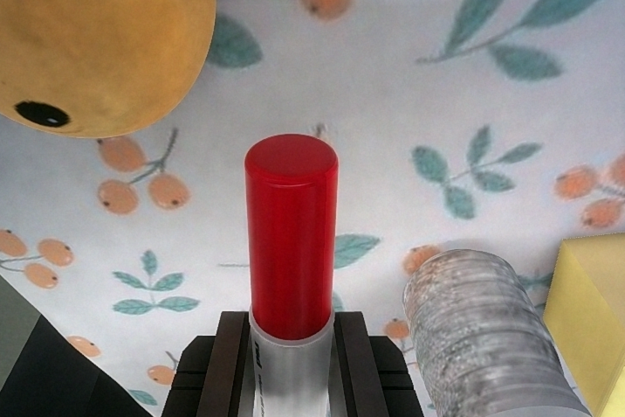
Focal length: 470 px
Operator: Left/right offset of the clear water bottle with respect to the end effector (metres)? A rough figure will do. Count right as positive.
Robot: +0.08
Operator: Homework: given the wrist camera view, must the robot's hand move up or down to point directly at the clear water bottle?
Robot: down
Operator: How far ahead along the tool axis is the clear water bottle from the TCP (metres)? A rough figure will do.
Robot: 0.08
